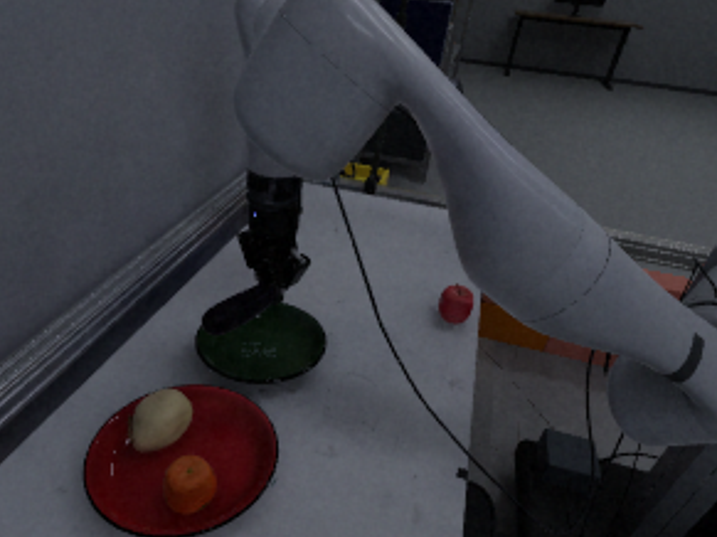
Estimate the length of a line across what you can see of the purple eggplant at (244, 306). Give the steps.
Real size ~ 12.2 cm
Edges: (202, 328), (272, 293)
Size in the image = sqrt((272 - 202)**2 + (328 - 293)**2) = 78 px
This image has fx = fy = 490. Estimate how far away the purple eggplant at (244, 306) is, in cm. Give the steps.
Depth = focal length * real size / size in the image = 490 * 12.2 / 78 = 76.6 cm
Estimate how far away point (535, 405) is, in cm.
158.8
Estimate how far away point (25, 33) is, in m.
0.751
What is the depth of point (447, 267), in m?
1.166
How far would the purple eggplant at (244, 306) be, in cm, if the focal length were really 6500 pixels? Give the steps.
Depth = focal length * real size / size in the image = 6500 * 12.2 / 78 = 1016.7 cm
